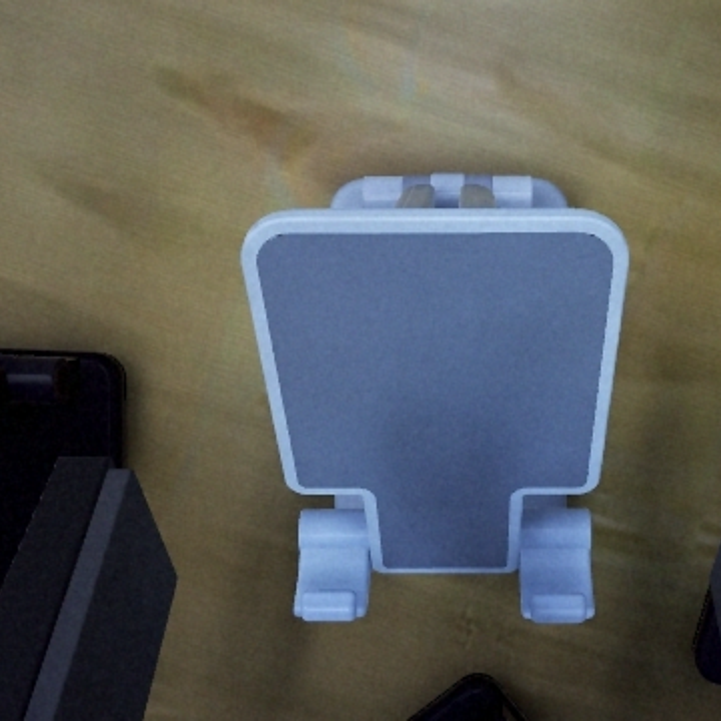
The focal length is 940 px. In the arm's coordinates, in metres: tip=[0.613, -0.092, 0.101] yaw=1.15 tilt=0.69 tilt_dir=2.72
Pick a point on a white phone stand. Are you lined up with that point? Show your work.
White phone stand: at (447, 319)
Going straight down, the gripper lands at: (450, 446)
Offset right in the picture ≈ -0.001 m
Offset up in the picture ≈ 0.026 m
Picture right, in the arm's axes = (cos(yaw), sin(yaw)) = (cos(1.15), sin(1.15)) = (0.408, 0.913)
Picture up, in the arm's axes = (-sin(yaw), cos(yaw)) = (-0.913, 0.408)
Move = offset right * picture right + offset up * picture up = -0.001 * (0.408, 0.913) + 0.026 * (-0.913, 0.408) = (-0.024, 0.010) m
Target = tip + move = (0.613, -0.092) + (-0.024, 0.010) = (0.589, -0.082) m
Distance to move = sqrt((-0.024)^2 + 0.010^2) = 0.026 m
Lined up (within 0.02 m)? 0.026 >= 0.02, so no
